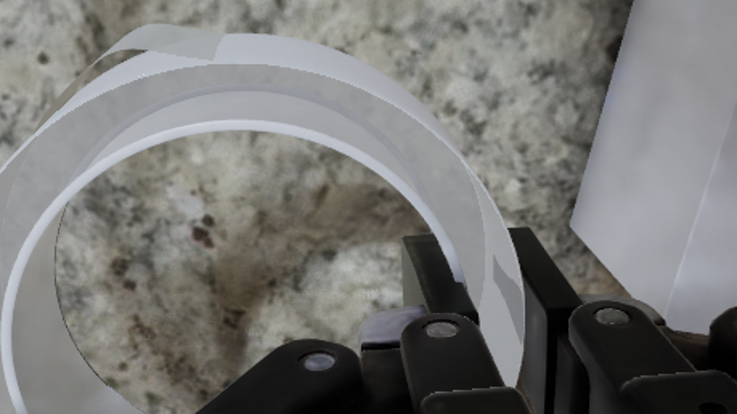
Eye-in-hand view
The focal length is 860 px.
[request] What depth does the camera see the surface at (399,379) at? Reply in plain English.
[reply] The surface at (399,379) sits about 12.5 cm away.
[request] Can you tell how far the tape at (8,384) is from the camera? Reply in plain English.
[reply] Estimated at 14.5 cm.
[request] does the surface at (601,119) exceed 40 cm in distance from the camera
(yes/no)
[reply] no
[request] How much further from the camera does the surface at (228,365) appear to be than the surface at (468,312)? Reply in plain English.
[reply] The surface at (228,365) sits 13.9 cm further back.
